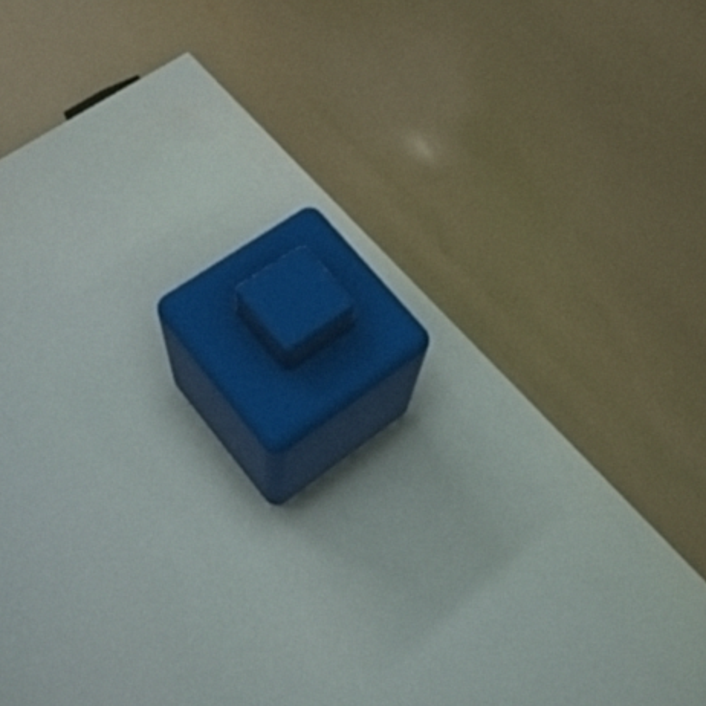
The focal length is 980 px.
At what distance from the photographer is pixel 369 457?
0.235m

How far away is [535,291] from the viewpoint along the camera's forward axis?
26.1 cm

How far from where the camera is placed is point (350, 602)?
0.220 m

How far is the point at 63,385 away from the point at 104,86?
94 mm

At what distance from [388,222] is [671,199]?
0.082 meters

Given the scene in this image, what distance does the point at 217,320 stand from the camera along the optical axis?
19.9 cm

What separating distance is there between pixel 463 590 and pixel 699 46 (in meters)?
0.189

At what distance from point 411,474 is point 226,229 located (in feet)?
0.269

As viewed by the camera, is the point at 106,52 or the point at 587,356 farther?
the point at 106,52

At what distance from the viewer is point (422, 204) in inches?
10.63

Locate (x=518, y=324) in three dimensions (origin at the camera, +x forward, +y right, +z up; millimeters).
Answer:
(256, 44, 7)

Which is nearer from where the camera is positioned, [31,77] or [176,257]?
[176,257]

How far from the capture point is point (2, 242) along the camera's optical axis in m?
0.253

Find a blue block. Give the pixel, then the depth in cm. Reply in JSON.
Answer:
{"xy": [329, 364], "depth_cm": 19.7}

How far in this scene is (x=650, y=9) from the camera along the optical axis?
12.11 inches

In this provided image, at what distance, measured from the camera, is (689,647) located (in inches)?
8.72

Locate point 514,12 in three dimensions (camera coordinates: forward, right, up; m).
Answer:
(0.303, 0.050, 0.106)

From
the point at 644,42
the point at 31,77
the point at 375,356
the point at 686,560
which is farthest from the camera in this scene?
the point at 644,42
